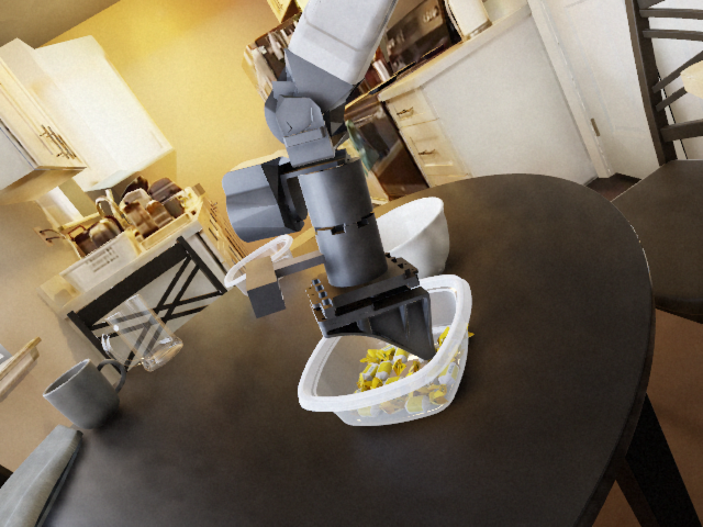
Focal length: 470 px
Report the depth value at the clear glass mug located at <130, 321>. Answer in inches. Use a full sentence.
From the lens, the clear glass mug located at <130, 321> is about 37.0 in away.
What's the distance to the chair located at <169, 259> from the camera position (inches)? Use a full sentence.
The z-distance from the camera to the chair located at <169, 259> is 64.8 in.
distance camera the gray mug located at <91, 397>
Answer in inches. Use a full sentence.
Seen from the camera, the gray mug located at <91, 397> lies at a depth of 32.8 in.
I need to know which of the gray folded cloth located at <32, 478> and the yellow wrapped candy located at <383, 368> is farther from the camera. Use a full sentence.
Checking the gray folded cloth located at <32, 478> against the yellow wrapped candy located at <383, 368>, the farther from the camera turns out to be the gray folded cloth.
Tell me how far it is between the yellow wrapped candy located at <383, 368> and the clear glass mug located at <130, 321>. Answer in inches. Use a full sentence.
The yellow wrapped candy located at <383, 368> and the clear glass mug located at <130, 321> are 25.8 in apart.
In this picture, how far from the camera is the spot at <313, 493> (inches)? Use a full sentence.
Along the camera's viewing axis, the spot at <313, 493> is 16.1 in out.
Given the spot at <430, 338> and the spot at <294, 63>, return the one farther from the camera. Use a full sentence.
Comparing the spot at <294, 63> and the spot at <430, 338>, the more distant object is the spot at <430, 338>.
